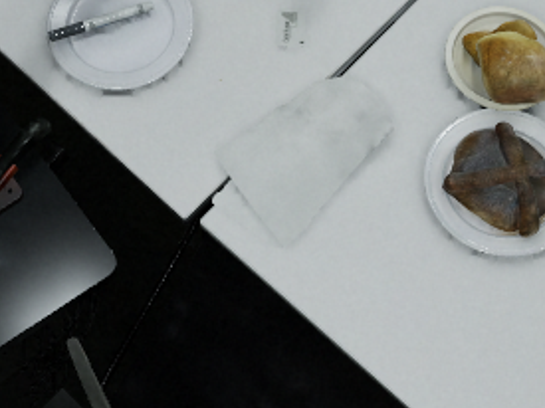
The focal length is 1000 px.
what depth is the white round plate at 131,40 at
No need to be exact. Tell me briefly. Roughly 127 centimetres.
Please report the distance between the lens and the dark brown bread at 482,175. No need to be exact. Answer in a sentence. That's 117 centimetres.
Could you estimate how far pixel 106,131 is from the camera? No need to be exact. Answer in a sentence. It's roughly 123 centimetres from the lens.
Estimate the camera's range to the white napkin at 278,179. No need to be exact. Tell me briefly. Looks like 120 centimetres.
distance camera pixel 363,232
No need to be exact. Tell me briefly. 119 centimetres or so.
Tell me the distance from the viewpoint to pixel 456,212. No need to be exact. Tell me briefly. 119 centimetres or so.
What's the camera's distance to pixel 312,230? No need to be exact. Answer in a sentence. It's about 119 centimetres away.
